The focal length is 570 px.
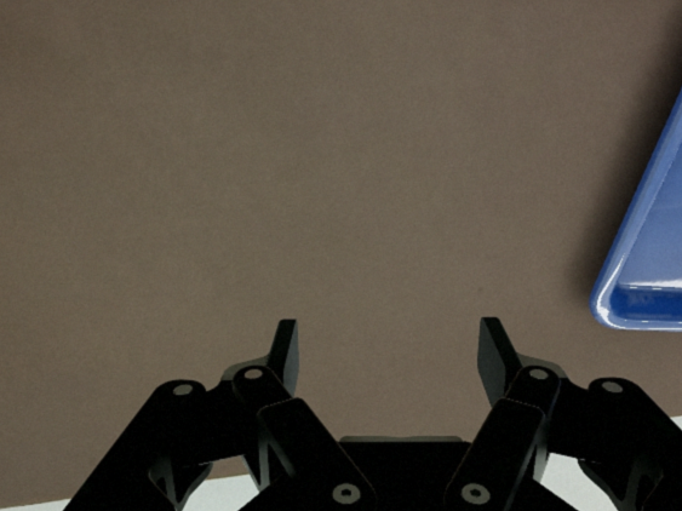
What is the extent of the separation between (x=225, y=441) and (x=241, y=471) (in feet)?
1.411

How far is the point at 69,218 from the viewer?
1.288 ft

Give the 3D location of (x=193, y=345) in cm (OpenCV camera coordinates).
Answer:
(-11.9, 7.3, 46.3)

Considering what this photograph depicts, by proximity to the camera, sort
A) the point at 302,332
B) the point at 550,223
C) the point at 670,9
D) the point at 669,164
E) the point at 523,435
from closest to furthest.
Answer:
the point at 523,435, the point at 670,9, the point at 669,164, the point at 550,223, the point at 302,332

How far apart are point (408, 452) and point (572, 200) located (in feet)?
1.127

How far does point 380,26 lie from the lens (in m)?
0.343

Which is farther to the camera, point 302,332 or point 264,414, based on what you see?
point 302,332

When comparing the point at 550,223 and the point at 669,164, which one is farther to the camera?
the point at 550,223

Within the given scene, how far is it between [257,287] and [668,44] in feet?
1.088

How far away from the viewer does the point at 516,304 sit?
1.553 feet

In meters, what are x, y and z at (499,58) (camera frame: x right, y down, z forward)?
(0.102, -0.126, 0.361)

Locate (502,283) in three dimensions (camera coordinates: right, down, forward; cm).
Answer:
(13.2, 2.3, 46.0)

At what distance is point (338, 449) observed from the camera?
0.404 feet

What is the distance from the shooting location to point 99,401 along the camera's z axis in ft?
1.591

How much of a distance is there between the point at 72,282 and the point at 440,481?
369mm

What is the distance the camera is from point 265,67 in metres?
0.350

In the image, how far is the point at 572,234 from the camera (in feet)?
1.443

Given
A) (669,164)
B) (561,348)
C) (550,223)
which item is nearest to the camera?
(669,164)

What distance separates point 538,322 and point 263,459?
39.4cm

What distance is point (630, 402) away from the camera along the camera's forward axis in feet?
0.471

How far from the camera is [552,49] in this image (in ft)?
1.182

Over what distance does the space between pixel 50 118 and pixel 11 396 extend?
248mm
